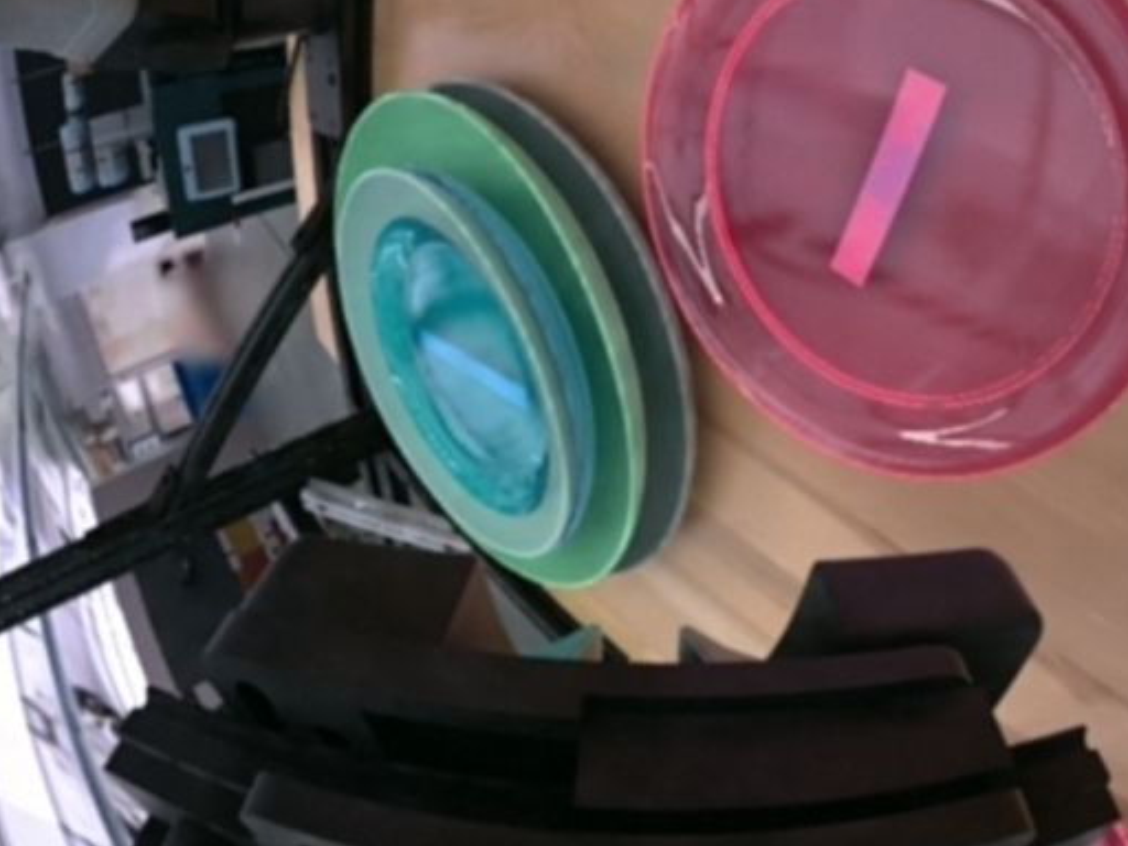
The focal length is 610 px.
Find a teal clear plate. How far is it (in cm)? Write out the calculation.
Location: (483, 369)
Opposite edges: (393, 218), (528, 514)
Apparent size = sqrt((528 - 393)^2 + (514 - 218)^2) = 325 px
True size ≈ 15.9 cm
Depth = focal length * true size / apparent size = 610 * 15.9 / 325 = 29.8 cm
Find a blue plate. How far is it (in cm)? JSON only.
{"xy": [536, 278], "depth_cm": 21.5}
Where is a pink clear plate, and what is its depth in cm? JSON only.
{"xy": [950, 247], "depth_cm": 13.8}
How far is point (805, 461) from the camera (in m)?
0.21
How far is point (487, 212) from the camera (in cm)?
22.0
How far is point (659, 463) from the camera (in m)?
0.25
